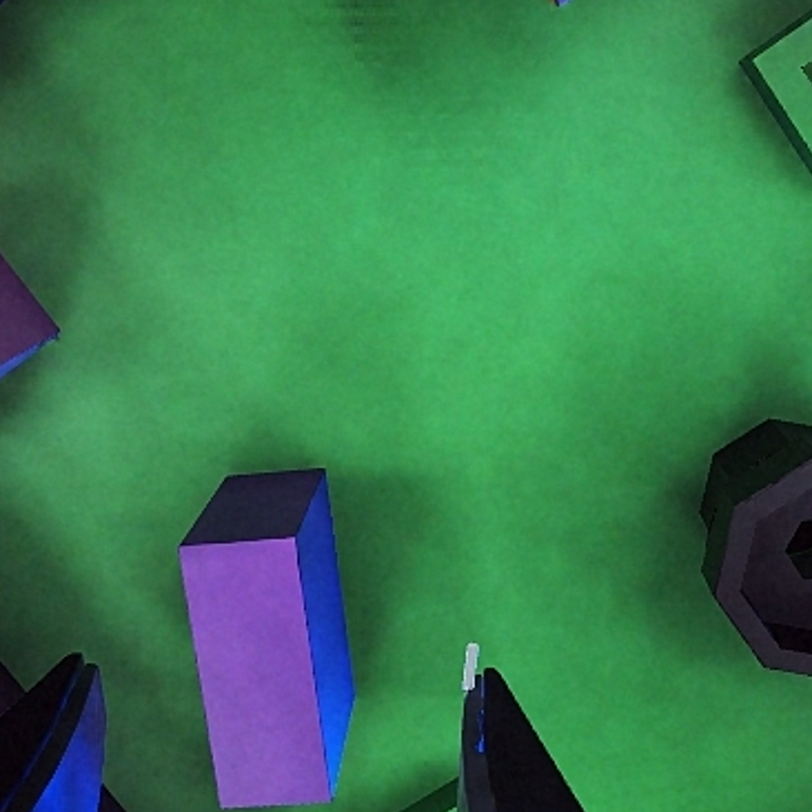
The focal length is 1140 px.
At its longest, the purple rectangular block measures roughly 4.4 cm.
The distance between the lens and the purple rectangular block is 14.3 cm.
